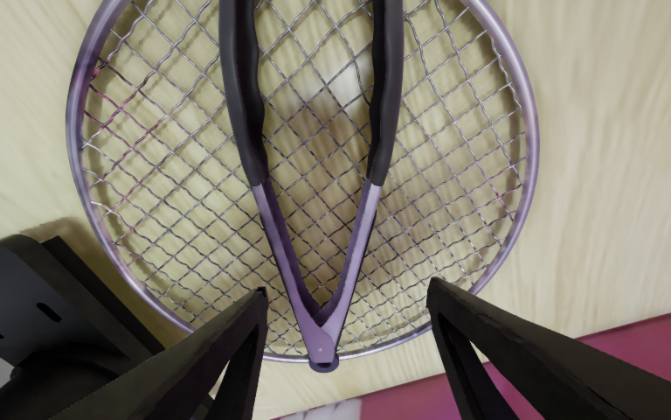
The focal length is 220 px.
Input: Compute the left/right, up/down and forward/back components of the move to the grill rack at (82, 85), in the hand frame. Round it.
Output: Left by 5 inches / up by 3 inches / forward by 2 inches.
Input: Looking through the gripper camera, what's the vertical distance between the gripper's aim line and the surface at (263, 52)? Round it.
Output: Up by 4 inches.
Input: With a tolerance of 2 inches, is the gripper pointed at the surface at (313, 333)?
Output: No.
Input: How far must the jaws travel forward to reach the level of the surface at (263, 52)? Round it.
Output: 2 inches.
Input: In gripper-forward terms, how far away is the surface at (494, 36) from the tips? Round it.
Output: 2 inches.
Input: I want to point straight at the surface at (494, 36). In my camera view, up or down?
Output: Up.
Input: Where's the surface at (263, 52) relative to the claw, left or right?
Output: Left.
